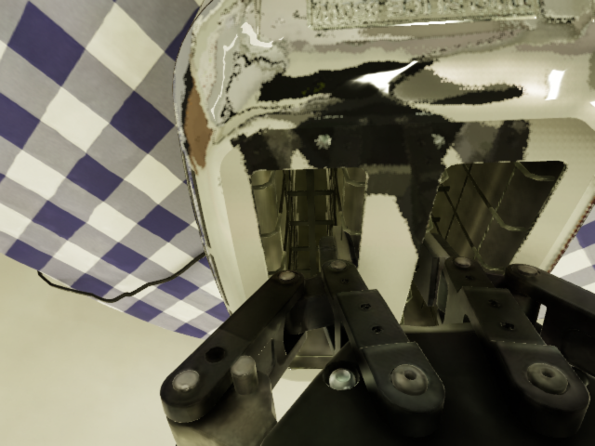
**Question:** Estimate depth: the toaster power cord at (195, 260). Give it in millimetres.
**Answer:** 414 millimetres

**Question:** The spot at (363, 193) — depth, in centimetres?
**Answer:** 12.8 centimetres

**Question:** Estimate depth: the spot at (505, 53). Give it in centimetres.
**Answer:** 8.4 centimetres

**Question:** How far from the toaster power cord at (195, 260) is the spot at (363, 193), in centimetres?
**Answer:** 32.6 centimetres

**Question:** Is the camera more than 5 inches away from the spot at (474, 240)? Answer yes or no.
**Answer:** yes

